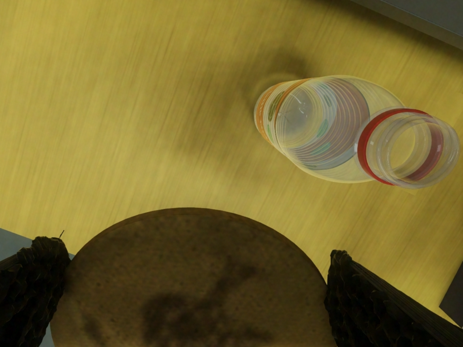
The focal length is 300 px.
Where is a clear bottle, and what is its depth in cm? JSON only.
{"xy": [331, 115], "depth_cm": 13.8}
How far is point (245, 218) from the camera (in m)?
0.09
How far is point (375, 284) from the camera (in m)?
0.07
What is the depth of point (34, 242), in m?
0.08
